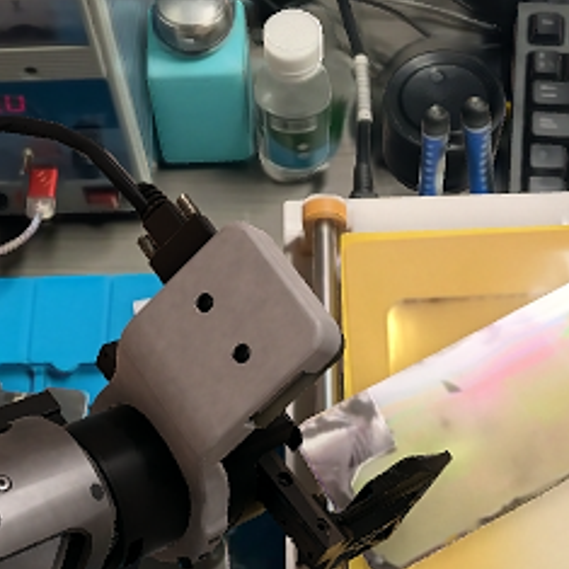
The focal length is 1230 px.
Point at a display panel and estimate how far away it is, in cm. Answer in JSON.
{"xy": [495, 424], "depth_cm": 49.9}
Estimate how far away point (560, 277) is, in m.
0.53
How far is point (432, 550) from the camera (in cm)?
48.1
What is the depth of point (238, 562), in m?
0.61
